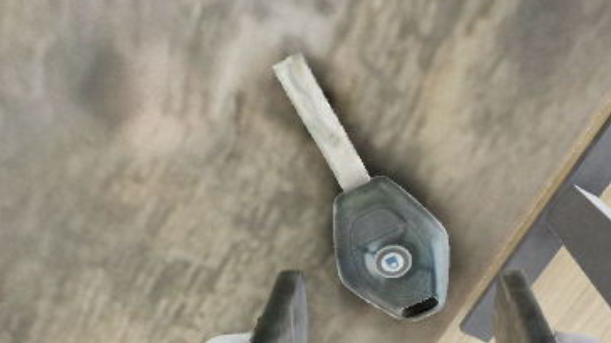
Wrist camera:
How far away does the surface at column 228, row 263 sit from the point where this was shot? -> 16.5cm.
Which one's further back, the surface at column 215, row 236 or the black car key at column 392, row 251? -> The surface at column 215, row 236.
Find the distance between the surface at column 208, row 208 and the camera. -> 16.0cm.
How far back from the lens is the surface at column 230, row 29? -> 14.2cm.
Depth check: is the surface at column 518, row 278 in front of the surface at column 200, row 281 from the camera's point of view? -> Yes.
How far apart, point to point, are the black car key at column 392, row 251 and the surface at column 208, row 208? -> 6.0cm.
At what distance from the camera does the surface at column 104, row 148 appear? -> 15.9cm.
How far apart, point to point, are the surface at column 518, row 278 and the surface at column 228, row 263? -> 9.5cm.
